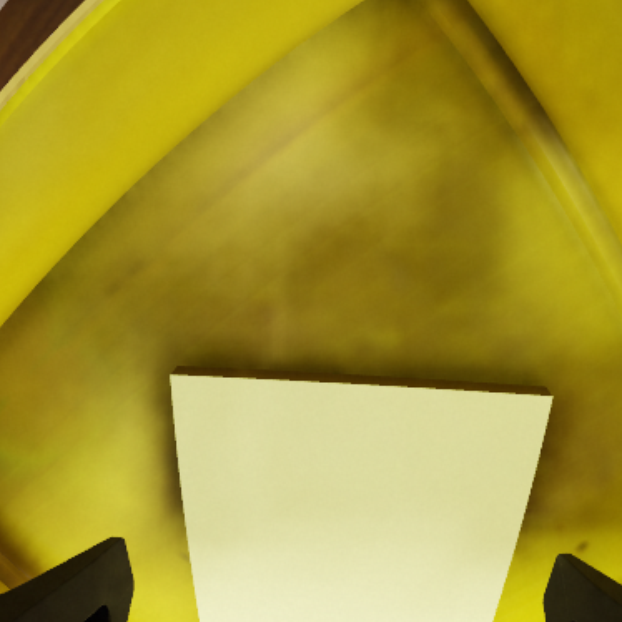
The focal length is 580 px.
Ranking the spot at (273, 599) and the spot at (190, 87) by distance from the camera, which comes out farther? Return JSON.
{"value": "spot at (273, 599)"}
Tell me the distance between the spot at (190, 87) and the spot at (523, 148). Use mm. Return JSON.
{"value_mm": 60}
What depth does the camera see the spot at (378, 348) at (mm)? Return JSON.
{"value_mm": 115}
Say the depth of the spot at (488, 424). Use mm. Return JSON.
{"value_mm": 112}
Which is further off, the spot at (523, 148) or the spot at (539, 594)? Return JSON.
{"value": "spot at (539, 594)"}
